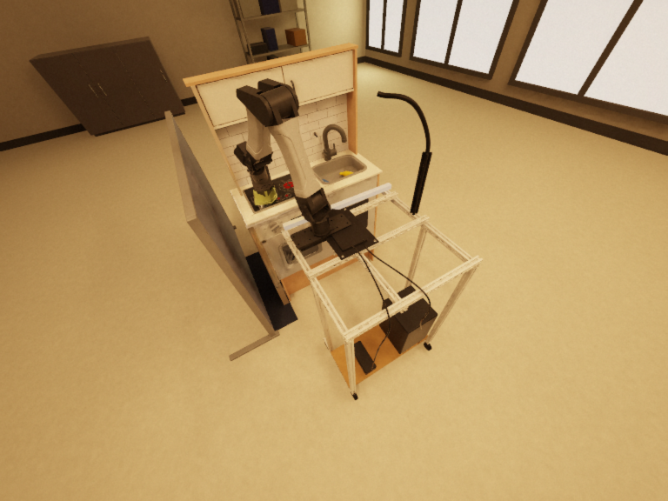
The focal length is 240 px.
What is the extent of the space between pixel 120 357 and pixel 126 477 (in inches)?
23.13

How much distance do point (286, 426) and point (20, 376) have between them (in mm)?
1524

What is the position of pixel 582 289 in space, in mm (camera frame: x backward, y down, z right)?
(-1388, 223, 1431)

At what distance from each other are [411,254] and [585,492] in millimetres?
1214

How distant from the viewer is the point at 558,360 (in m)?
1.16

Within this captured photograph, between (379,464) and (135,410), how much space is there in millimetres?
1166

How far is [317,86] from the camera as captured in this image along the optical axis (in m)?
0.95

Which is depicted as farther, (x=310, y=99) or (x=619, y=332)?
(x=619, y=332)

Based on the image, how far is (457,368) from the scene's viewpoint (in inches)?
46.21

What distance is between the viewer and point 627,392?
1.06 m

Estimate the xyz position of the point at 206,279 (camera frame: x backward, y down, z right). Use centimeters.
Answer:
(-164.7, 19.9, -87.1)

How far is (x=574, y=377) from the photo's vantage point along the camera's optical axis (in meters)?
1.11

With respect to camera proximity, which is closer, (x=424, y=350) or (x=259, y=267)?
(x=424, y=350)

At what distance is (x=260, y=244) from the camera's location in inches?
41.94

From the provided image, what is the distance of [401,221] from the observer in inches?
73.48

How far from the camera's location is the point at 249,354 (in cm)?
129.6

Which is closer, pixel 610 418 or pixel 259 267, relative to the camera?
pixel 610 418

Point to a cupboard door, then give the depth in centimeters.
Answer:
(296,75), 89.0 centimeters
